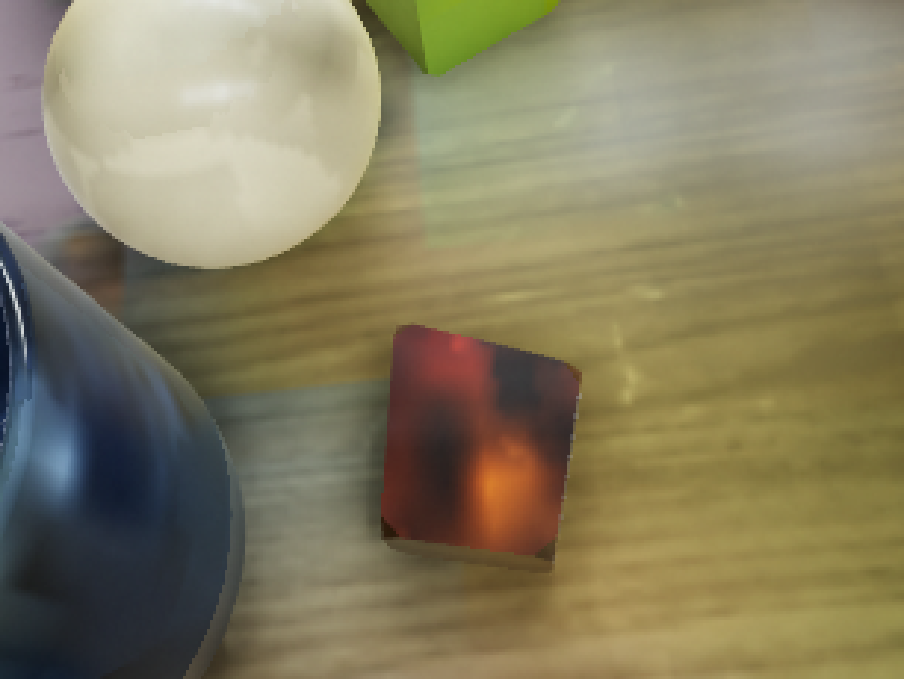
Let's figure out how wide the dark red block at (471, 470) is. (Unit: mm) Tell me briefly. Around 37 mm, I'd say.
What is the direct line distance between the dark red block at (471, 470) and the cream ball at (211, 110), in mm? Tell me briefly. It's about 85 mm.
